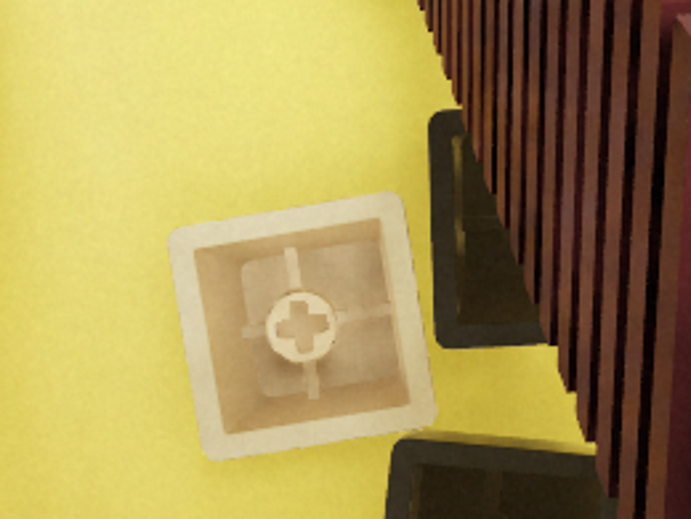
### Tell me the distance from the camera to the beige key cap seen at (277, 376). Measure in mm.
159 mm.

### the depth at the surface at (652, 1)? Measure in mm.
66 mm.

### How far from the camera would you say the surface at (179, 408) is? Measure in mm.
160 mm.

